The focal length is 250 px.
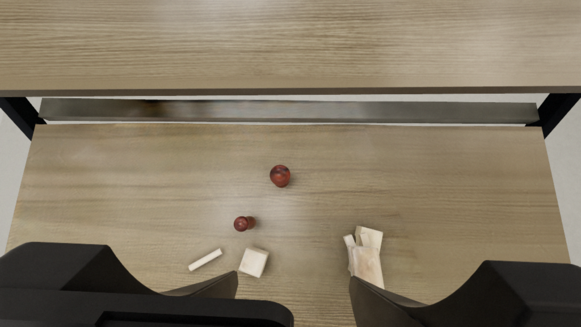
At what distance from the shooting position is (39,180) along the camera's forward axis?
375 millimetres

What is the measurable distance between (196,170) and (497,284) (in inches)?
14.84

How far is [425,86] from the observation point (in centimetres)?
26.2

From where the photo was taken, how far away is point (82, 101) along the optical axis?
401 mm

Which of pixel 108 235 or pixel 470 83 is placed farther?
pixel 108 235

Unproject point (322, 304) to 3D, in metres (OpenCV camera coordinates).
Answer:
(0.044, 0.192, 0.338)

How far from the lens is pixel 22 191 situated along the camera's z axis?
37.2cm

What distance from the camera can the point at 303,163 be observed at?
377 mm

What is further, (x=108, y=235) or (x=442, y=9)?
(x=108, y=235)

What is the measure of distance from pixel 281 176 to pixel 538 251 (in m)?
0.377

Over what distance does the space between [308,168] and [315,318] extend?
20.6cm

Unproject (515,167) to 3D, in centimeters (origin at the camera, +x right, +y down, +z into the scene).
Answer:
(33.9, 0.6, 37.4)

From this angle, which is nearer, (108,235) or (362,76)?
(362,76)

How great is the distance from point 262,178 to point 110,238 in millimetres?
233

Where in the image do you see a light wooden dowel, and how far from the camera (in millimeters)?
(209, 259), 343 millimeters

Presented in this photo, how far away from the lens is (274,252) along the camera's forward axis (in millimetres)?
352

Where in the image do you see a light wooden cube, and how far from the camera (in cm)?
(249,259), 32.2 cm

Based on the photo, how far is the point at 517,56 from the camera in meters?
0.268

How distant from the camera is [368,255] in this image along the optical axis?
0.935ft
